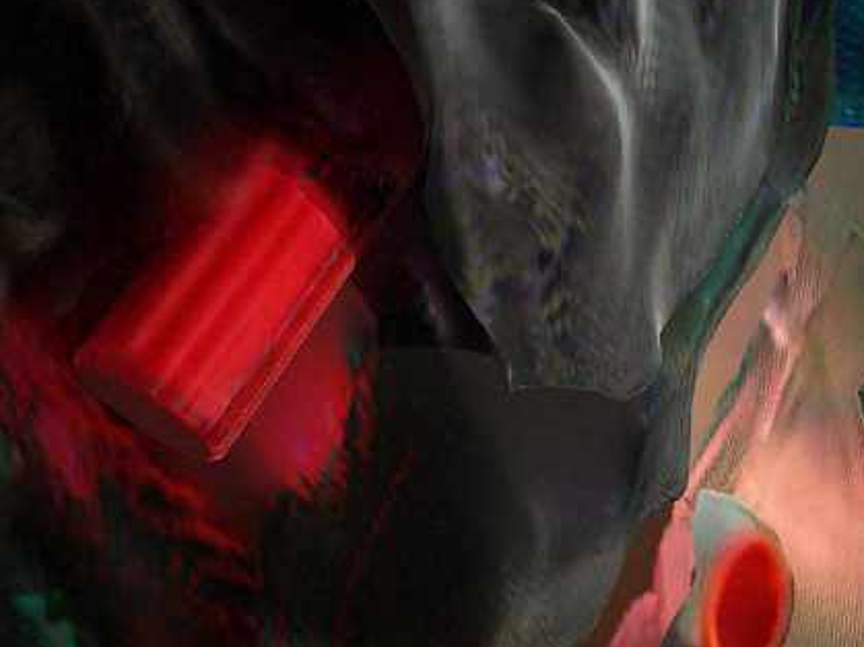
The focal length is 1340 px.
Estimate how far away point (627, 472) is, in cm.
53.4
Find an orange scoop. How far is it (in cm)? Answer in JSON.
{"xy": [728, 608], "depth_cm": 75.2}
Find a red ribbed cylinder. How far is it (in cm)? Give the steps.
Location: (196, 355)
Opposite edges: (136, 424), (391, 55)
Span in pixels = √((391 − 136)² + (424 − 55)²) = 449 px
Actual span ≈ 9.8 cm
Distance from the camera = focal length × actual span / span in pixels = 1340 × 9.8 / 449 = 29.2 cm
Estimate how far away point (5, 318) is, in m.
0.289
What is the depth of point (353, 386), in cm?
35.7
